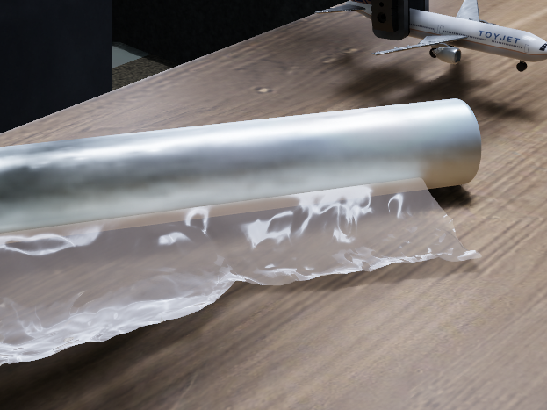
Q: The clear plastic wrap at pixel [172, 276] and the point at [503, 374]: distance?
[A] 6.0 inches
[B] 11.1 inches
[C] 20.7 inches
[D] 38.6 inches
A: A
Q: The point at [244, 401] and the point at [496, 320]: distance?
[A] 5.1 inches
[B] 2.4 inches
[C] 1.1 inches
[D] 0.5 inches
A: A
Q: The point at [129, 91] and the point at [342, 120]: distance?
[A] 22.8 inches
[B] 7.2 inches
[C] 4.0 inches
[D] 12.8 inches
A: B
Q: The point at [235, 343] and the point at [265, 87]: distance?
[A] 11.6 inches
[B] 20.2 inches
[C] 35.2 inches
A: A
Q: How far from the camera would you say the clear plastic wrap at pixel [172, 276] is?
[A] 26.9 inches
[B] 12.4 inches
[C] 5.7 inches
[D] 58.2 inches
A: A
